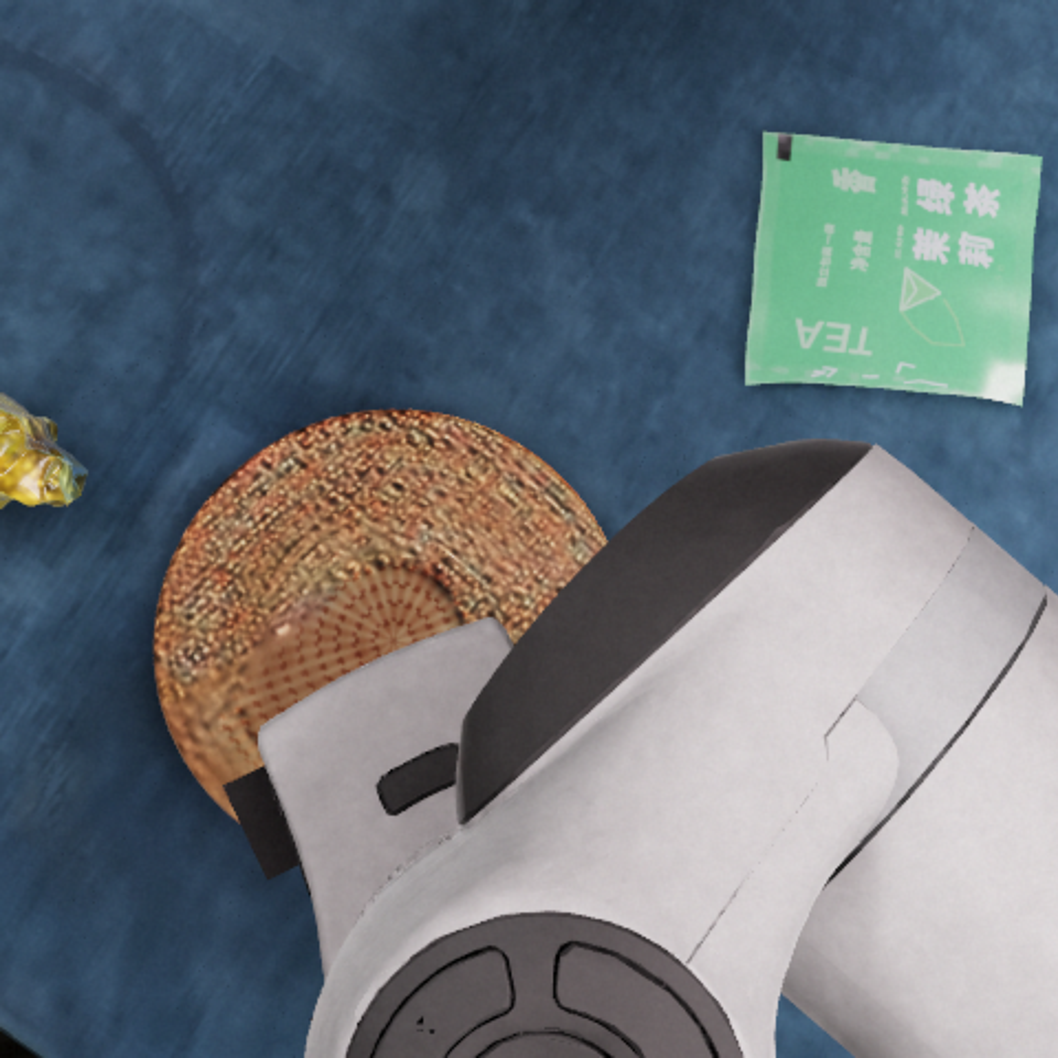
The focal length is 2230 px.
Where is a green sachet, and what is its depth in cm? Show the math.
Position in the image: (829, 303)
Opposite edges: (754, 258), (1031, 279)
Apparent size = sqrt((1031 - 754)^2 + (279 - 258)^2) = 278 px
Real size: about 9.6 cm
Depth = focal length * real size / apparent size = 2230 * 9.6 / 278 = 77.0 cm
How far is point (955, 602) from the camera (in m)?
0.412
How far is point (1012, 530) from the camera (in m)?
0.766
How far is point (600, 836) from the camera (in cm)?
37.7
